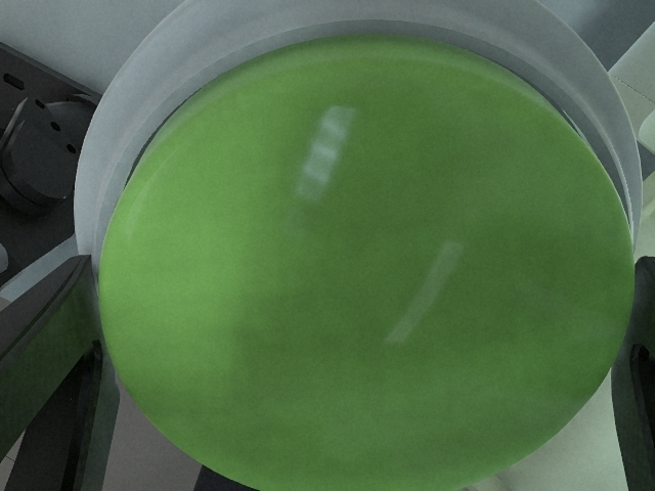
* **pixel (x=374, y=280) observed depth:** 8 centimeters
* **pixel (x=119, y=76) observed depth:** 10 centimeters
* **pixel (x=519, y=353) observed depth:** 9 centimeters
* **pixel (x=257, y=92) observed depth:** 8 centimeters
